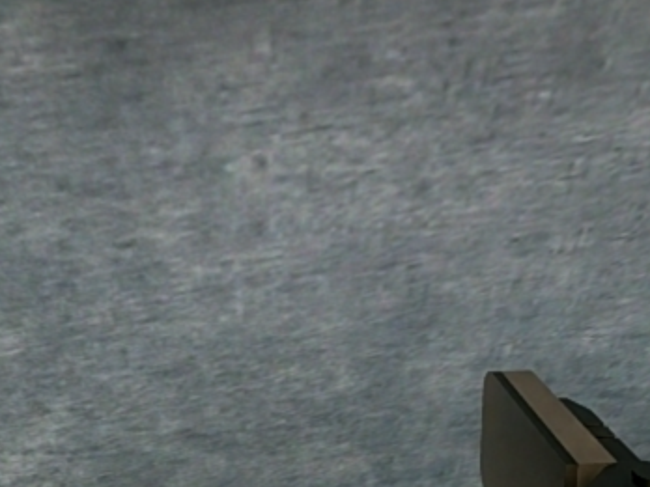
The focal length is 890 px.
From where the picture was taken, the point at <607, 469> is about 0.108 meters away.
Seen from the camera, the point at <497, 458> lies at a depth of 0.141 meters.
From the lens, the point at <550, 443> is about 0.117 meters away.
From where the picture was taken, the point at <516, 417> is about 0.131 meters away.
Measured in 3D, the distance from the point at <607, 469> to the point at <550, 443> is 0.011 meters.
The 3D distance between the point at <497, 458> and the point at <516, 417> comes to 0.013 meters.
